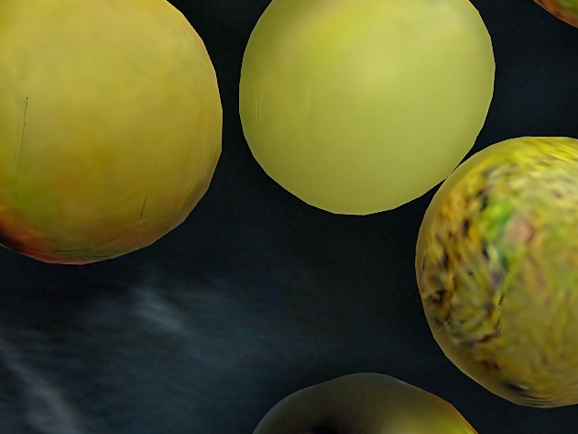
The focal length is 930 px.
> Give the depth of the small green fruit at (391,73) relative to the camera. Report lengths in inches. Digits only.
4.0
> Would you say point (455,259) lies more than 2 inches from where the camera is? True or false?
True
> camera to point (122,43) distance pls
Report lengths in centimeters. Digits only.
8.7
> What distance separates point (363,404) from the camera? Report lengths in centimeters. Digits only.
10.2
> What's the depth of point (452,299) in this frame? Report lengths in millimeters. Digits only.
110
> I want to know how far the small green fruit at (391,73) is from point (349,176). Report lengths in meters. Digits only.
0.013
